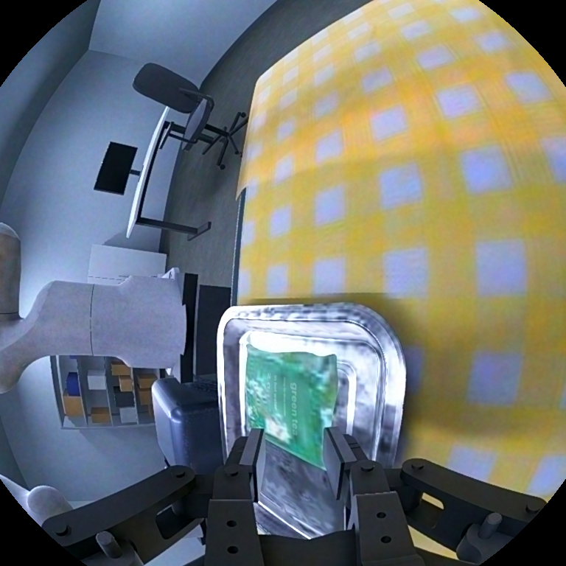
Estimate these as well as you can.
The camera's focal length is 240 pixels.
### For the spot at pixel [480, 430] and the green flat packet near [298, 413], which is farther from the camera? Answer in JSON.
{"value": "green flat packet near [298, 413]"}

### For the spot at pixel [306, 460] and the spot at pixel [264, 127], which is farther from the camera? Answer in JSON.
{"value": "spot at pixel [264, 127]"}

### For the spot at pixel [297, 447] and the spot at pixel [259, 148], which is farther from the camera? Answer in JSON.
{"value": "spot at pixel [259, 148]"}

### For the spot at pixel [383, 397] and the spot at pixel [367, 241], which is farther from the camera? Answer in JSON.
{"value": "spot at pixel [367, 241]"}

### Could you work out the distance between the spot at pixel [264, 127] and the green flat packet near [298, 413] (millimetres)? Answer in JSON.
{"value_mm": 298}

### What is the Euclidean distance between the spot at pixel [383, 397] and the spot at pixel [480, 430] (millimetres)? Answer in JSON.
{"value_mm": 59}

